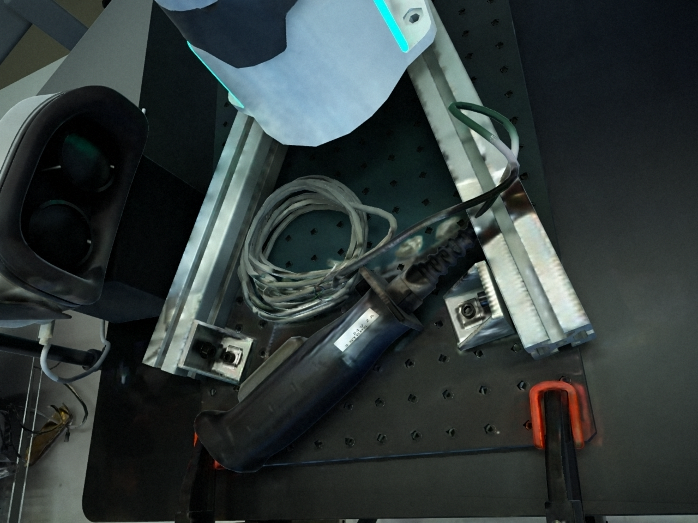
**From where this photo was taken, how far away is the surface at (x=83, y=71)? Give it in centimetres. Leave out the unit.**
128.4

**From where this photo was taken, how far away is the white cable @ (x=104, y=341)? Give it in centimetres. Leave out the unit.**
55.5

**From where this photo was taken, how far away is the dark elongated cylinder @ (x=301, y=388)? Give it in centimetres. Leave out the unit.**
39.3

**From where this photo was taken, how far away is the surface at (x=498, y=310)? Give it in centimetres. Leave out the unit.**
34.9

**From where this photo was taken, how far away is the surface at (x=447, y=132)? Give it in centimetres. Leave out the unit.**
41.3

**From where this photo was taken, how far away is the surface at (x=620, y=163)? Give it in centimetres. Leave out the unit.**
40.0

